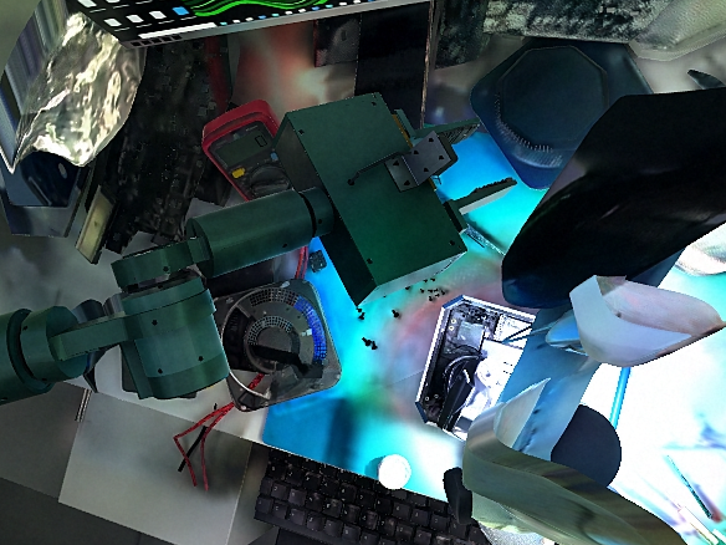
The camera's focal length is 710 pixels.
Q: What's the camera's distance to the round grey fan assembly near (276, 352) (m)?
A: 0.71 meters
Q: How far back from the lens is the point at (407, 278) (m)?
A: 0.53 meters
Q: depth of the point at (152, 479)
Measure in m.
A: 0.85 meters
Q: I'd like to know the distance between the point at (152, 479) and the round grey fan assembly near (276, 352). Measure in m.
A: 0.27 meters
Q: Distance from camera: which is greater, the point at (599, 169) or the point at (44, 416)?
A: the point at (44, 416)
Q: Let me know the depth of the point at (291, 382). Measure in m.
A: 0.71 meters
